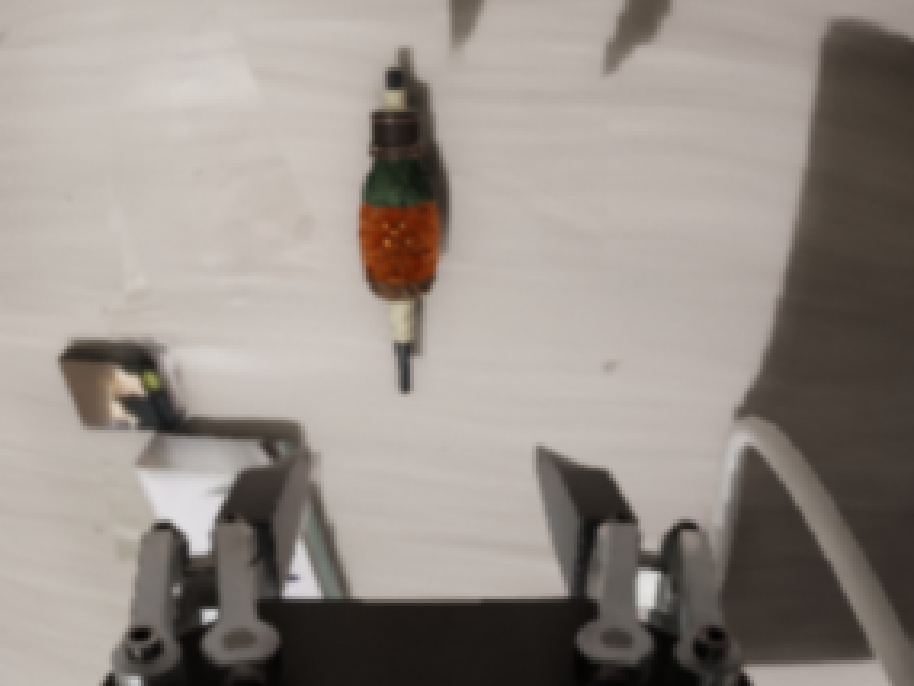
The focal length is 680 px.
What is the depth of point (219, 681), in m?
0.08
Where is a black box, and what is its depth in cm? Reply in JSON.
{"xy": [126, 395], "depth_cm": 39.3}
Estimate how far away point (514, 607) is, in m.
0.10
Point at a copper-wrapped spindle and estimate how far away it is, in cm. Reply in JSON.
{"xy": [408, 235], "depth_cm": 30.2}
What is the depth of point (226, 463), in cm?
39.9
